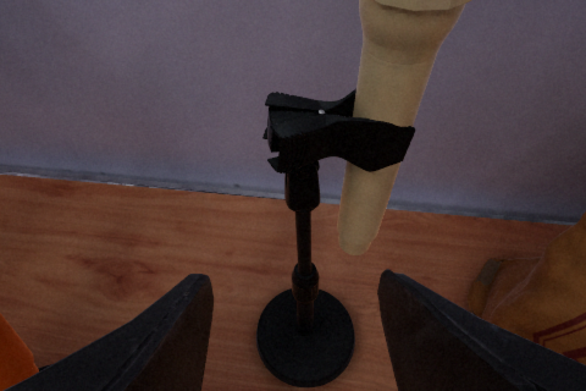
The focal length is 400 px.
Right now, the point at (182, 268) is 43.8 cm from the gripper tips.
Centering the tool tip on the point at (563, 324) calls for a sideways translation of 21.9 cm to the right.
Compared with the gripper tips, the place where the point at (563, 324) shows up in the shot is lower.
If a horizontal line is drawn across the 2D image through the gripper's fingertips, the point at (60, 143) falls above it.
